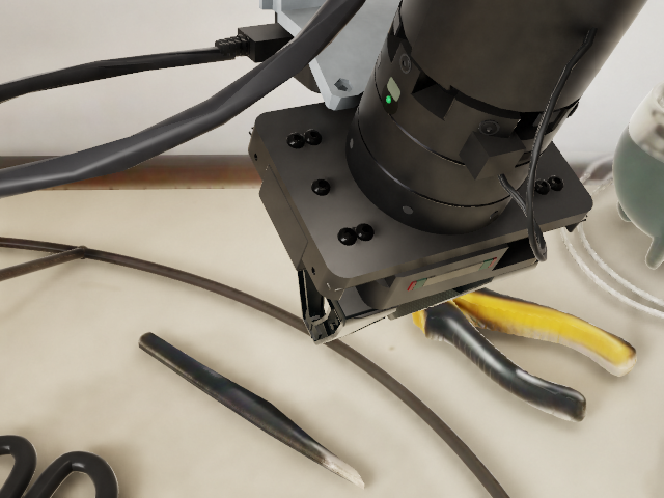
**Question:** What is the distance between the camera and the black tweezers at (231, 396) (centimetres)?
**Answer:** 39.9 cm

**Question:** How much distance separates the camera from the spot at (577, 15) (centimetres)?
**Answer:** 20.5 cm

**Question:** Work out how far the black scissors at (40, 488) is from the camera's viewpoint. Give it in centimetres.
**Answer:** 35.1 cm

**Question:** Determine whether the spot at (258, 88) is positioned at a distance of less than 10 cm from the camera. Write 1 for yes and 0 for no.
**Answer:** 0

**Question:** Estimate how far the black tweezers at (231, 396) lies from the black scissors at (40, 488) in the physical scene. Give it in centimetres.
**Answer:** 8.9 cm

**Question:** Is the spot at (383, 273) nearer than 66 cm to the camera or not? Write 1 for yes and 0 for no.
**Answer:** 1

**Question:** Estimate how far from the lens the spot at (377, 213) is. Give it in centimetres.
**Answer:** 27.4 cm

